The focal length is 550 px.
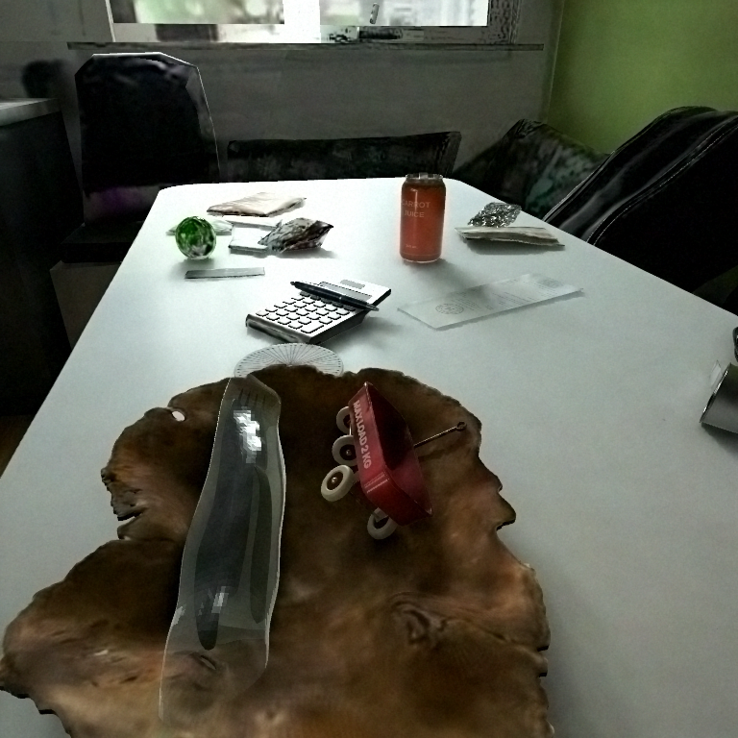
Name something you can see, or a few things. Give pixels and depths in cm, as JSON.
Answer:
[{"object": "calculator", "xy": [328, 315], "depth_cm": 61.3}, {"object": "green sphere", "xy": [200, 235], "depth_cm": 82.2}, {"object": "till receipt", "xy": [435, 306], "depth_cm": 68.4}, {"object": "small packet", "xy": [283, 236], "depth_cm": 88.6}, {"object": "red toy wagon", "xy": [373, 449], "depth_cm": 31.0}, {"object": "drink can", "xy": [429, 221], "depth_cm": 80.7}]

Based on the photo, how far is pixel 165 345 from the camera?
0.59 metres

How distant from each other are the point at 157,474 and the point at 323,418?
0.12 m

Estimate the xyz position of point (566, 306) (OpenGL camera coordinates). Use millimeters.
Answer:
(247, 79, -692)

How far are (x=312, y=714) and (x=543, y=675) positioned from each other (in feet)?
0.31

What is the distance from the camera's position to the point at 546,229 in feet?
3.38

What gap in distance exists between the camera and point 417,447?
0.38 m

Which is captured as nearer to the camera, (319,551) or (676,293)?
(319,551)

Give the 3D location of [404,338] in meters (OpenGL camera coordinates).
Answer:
(0.038, 0.033, -0.604)

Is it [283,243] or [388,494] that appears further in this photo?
[283,243]

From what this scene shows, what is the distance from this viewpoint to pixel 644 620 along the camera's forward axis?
29.5 cm

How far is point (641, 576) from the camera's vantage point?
32.1cm

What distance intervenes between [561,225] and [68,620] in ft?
3.90

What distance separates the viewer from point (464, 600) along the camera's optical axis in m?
0.27

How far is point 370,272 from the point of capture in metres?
0.80

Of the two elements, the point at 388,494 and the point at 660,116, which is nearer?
the point at 388,494

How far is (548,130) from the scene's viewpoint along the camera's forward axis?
1.87 meters

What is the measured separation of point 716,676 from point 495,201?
1.12 metres
